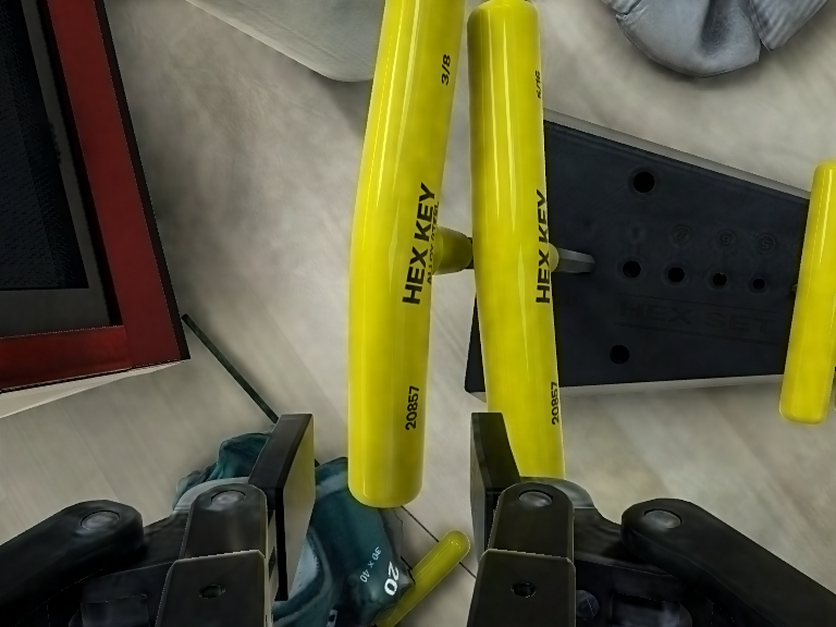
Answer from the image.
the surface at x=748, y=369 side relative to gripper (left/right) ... Right
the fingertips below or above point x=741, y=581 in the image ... Above
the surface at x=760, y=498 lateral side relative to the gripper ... Right
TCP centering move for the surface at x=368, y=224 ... Left: 0.005 m; up: 0.050 m
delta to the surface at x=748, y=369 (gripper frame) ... Right: 0.147 m; down: 0.029 m; forward: 0.143 m
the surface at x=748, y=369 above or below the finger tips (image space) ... Above
